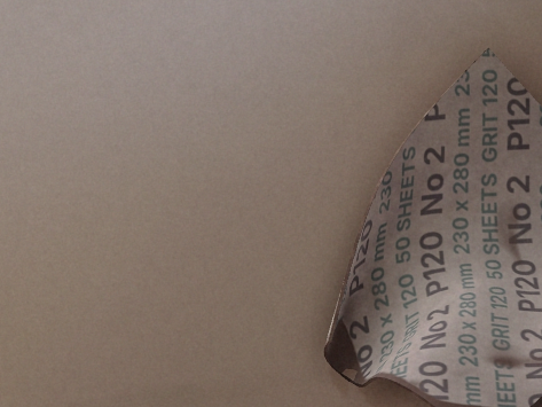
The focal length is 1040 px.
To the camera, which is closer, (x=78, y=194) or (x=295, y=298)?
(x=295, y=298)

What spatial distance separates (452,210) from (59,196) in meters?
0.14

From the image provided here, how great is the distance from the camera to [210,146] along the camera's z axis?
36.3cm

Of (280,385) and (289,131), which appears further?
(289,131)

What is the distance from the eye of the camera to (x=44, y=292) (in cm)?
34.3

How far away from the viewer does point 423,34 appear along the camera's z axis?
37.4 cm

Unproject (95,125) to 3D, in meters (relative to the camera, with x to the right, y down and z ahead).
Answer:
(-0.063, -0.028, 0.375)

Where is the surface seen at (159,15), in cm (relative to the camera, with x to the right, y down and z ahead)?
(-4.2, -7.1, 39.8)

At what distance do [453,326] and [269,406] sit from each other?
0.06 m

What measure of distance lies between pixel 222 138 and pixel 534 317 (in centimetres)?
12.5

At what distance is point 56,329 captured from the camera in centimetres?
33.6

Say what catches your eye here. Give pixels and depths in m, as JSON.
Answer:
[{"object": "curled sandpaper", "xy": [452, 337], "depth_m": 0.292}]

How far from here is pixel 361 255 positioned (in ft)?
1.03

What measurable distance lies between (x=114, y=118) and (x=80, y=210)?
0.04 meters

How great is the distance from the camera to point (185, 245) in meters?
0.34

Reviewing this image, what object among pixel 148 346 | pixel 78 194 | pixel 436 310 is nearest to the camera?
pixel 436 310

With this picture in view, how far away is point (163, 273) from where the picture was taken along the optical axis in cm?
34.0

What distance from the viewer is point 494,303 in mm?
305
